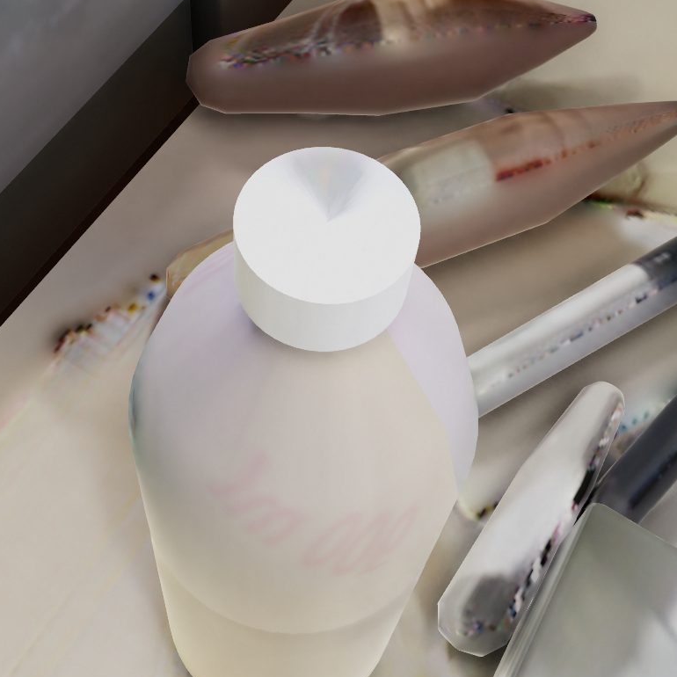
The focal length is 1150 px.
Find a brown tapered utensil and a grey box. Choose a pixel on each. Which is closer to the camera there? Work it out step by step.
Brown tapered utensil: pixel (508, 188), depth ≈ 43.3 cm
Grey box: pixel (608, 654), depth ≈ 32.8 cm
Depths: 32.8 < 43.3
Closer to the camera: grey box
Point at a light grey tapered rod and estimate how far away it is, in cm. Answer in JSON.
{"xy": [562, 491], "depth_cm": 39.2}
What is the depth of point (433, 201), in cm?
42.6
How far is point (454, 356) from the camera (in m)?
0.22
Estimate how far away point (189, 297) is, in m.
0.22
